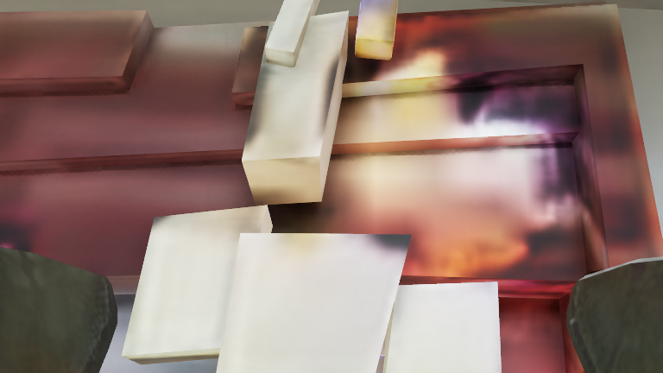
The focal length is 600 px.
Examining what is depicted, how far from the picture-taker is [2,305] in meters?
0.076

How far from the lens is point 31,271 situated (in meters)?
0.083

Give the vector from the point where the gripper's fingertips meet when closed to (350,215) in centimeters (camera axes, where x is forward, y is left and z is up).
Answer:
(4.8, -0.4, 0.7)

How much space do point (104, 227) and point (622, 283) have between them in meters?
0.123

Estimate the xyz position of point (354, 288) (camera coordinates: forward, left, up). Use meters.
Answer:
(0.102, -0.004, -0.018)

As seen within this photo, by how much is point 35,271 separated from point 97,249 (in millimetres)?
72

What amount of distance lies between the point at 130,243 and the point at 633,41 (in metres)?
0.183

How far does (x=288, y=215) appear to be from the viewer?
157 mm

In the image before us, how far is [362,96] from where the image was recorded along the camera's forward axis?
16.4cm

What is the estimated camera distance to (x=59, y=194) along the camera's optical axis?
0.160m

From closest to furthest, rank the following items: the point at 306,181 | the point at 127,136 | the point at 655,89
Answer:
the point at 306,181
the point at 127,136
the point at 655,89

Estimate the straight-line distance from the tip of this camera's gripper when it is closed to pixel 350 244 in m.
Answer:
0.006

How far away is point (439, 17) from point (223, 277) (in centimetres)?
9.9

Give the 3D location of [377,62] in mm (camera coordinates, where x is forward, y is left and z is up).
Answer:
(160, -12, 33)

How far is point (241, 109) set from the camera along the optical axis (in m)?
0.163

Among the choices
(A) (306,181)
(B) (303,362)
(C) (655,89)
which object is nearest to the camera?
(B) (303,362)

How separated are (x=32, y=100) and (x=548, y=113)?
14.1cm

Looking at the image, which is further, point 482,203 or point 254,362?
point 482,203

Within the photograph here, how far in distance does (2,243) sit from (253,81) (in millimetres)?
78

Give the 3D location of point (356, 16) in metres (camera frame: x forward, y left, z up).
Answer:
(0.175, -0.007, 0.050)

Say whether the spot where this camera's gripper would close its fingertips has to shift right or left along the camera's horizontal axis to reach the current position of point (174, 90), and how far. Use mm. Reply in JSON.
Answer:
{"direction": "left", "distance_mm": 45}

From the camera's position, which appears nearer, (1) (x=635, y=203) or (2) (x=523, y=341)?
(1) (x=635, y=203)

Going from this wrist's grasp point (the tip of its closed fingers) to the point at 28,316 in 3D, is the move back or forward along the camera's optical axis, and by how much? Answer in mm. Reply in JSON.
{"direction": "back", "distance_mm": 27}

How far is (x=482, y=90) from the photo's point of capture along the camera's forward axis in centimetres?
16.5

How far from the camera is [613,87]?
0.513ft

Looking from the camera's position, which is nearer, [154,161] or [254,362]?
[254,362]

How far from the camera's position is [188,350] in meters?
0.105
